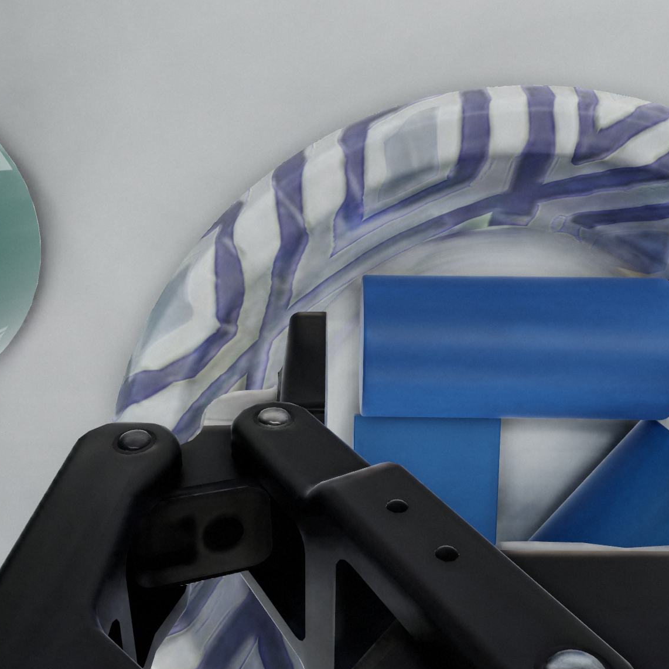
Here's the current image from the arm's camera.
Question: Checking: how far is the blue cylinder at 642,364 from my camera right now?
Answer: 16.0 centimetres.

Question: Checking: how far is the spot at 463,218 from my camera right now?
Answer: 17.6 centimetres.

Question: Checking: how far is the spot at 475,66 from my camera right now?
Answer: 18.1 centimetres.

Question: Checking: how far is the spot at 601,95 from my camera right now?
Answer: 14.8 centimetres.

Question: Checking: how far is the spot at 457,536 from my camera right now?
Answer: 9.1 centimetres.

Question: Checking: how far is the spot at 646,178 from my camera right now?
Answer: 15.1 centimetres.

